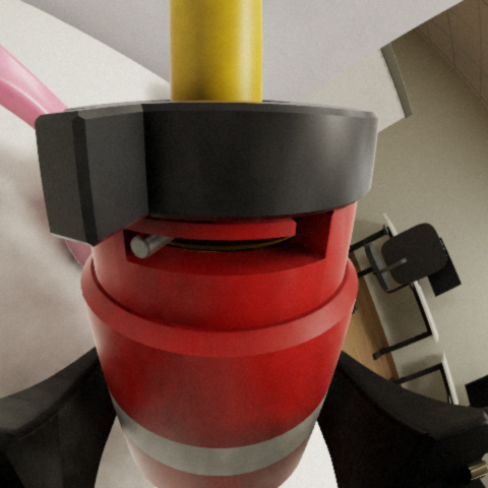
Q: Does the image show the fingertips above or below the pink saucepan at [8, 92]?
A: below
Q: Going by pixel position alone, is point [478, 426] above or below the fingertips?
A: below
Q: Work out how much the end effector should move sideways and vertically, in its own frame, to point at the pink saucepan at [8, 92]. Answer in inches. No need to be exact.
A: left 3 inches, up 4 inches
